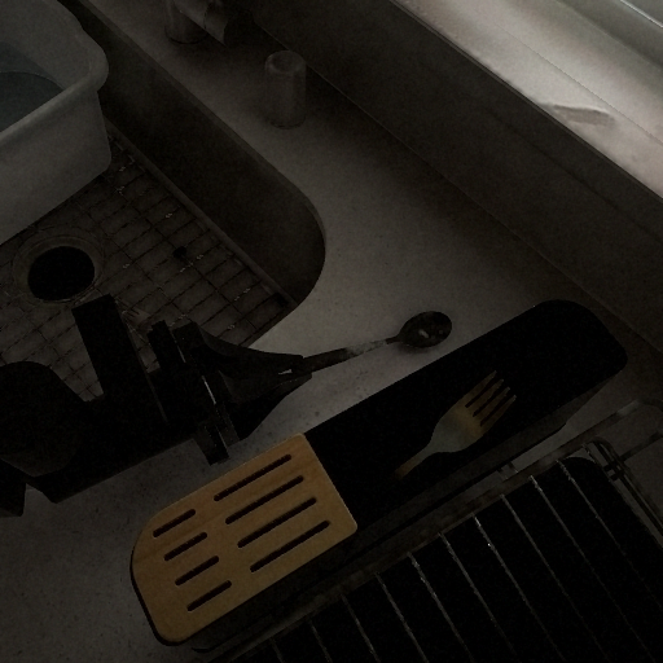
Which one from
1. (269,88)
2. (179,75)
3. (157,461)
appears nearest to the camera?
(157,461)

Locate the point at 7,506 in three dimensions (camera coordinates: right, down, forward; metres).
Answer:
(-0.216, 0.117, 0.445)

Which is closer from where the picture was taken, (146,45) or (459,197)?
(459,197)

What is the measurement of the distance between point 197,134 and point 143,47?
0.110m

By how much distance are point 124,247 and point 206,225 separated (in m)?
0.116

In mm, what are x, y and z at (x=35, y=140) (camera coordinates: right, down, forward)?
(-348, -224, 785)

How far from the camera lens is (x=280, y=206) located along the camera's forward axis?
0.739 m

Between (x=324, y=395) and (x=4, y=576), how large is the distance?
0.282 metres

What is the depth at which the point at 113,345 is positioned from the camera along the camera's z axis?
0.396 m

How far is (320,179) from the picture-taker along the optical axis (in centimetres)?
68.7

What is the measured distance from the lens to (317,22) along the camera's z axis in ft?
2.305

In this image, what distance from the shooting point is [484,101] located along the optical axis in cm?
59.5

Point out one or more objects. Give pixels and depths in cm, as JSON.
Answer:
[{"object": "metal sink grid", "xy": [181, 253], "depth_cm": 89.0}, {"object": "slotted wooden utensil", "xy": [207, 540], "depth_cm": 33.6}, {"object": "spoon", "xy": [427, 330], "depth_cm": 61.2}, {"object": "fork", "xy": [455, 437], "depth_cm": 39.1}]

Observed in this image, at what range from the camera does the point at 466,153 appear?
2.143 feet

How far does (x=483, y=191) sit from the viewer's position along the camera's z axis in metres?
0.668

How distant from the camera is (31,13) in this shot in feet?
2.799

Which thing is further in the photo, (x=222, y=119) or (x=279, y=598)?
(x=222, y=119)

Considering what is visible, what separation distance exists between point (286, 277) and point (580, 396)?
0.514 meters
